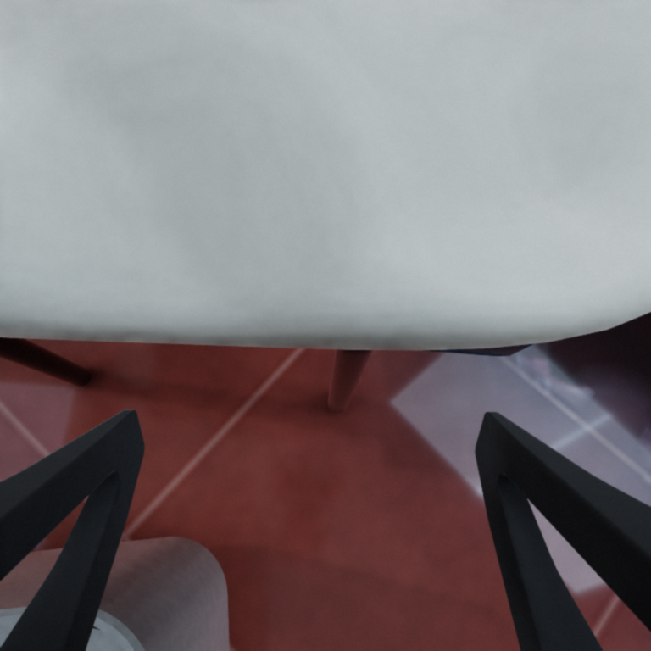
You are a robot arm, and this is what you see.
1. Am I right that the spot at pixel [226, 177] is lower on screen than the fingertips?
no
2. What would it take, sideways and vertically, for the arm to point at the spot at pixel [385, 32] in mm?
16 millimeters right, 86 millimeters up
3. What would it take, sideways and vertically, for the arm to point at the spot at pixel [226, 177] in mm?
16 millimeters left, 61 millimeters up
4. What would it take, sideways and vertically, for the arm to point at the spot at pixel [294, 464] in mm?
28 millimeters left, 289 millimeters down
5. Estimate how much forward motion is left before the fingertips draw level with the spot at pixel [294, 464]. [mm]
248 millimeters
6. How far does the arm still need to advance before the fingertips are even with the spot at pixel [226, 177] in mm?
8 millimeters
